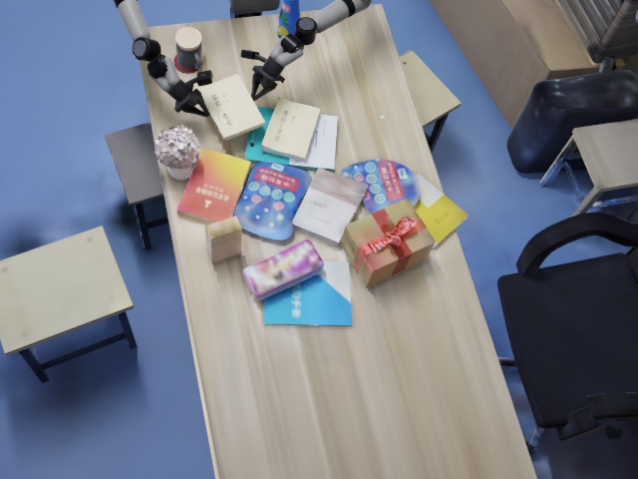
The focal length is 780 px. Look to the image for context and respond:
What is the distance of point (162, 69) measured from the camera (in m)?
2.232

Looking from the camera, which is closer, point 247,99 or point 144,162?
point 247,99

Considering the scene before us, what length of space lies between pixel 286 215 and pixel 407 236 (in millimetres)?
358

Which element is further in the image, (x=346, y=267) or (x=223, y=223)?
(x=346, y=267)

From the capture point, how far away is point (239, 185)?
90.96 inches

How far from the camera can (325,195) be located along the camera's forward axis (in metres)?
2.323

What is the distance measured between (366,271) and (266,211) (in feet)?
1.145

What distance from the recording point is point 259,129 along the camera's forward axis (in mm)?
2413

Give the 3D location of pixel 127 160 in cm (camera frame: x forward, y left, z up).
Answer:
(270.3, 66.3, 27.4)

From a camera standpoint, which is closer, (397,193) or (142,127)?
(397,193)

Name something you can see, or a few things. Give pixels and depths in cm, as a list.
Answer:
- blue booklet [298,303]: 218.3 cm
- orange book [219,183]: 230.7 cm
- stool [144,184]: 266.7 cm
- beige book [288,124]: 240.6 cm
- gold gift box [395,243]: 210.6 cm

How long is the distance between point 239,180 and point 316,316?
47.5cm

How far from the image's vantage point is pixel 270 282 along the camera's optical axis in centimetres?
214.8

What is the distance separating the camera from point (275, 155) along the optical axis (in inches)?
93.71

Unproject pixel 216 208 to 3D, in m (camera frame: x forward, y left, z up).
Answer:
(2.268, 0.296, 0.091)

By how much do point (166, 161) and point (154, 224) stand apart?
2.303 feet

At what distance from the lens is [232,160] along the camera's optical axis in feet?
7.685

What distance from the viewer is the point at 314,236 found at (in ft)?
7.471
